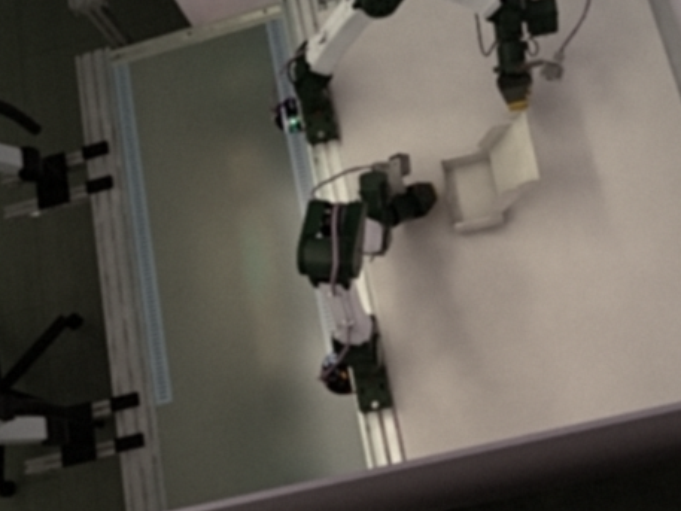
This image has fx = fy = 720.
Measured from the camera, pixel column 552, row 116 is 157 cm away.
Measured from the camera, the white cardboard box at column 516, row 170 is 142 cm away.
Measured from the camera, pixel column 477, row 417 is 137 cm away.
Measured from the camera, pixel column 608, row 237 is 144 cm away.
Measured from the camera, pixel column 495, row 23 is 144 cm away.
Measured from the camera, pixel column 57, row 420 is 147 cm away.
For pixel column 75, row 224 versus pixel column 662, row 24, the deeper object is pixel column 75, row 224.
